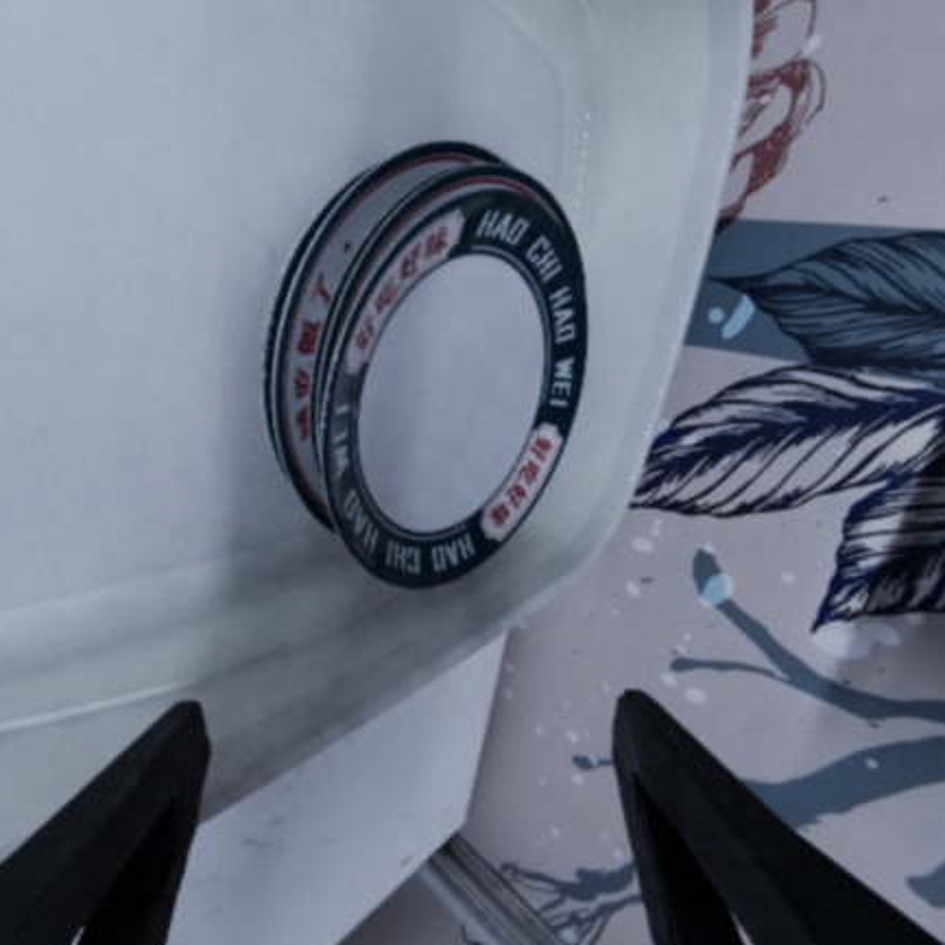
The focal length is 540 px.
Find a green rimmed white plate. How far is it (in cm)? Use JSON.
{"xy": [463, 428], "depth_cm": 26.0}
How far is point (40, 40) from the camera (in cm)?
14.6
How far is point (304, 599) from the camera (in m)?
0.249
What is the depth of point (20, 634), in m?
0.187
